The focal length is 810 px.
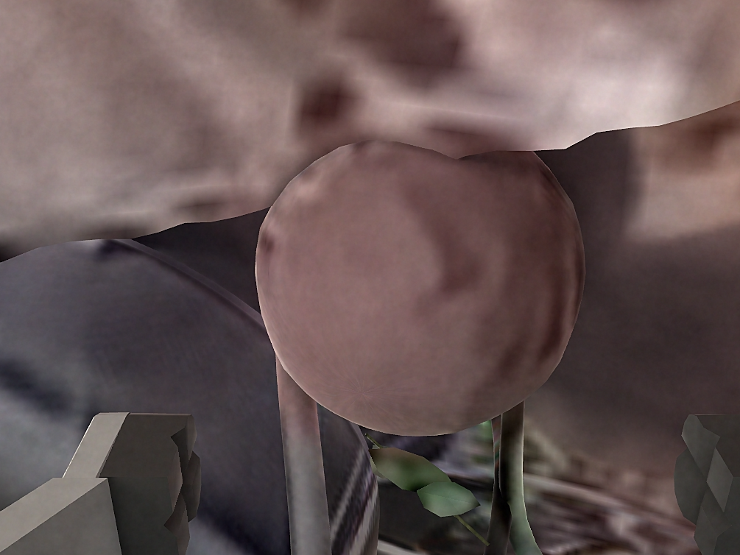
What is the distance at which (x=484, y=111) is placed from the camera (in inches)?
5.48

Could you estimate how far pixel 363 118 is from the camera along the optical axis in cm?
15.4

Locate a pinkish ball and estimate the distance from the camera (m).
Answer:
(406, 284), 0.142 m

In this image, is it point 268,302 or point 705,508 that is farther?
point 268,302

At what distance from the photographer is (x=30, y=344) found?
206 mm

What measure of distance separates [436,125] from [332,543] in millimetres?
142

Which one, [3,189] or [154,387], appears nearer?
[3,189]

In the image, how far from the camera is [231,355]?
0.786ft

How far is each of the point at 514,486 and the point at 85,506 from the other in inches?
4.18

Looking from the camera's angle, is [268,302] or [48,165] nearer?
[48,165]

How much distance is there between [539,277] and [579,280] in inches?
0.65

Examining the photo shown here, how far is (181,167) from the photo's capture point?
0.151m

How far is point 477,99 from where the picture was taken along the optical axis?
139 millimetres

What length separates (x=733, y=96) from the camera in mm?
126

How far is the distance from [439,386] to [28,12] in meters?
0.094

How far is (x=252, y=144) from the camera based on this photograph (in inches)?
6.26

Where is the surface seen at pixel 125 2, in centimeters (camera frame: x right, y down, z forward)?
(-4.3, -4.8, 14.3)

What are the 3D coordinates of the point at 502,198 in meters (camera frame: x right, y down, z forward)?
(0.024, -0.014, 0.146)
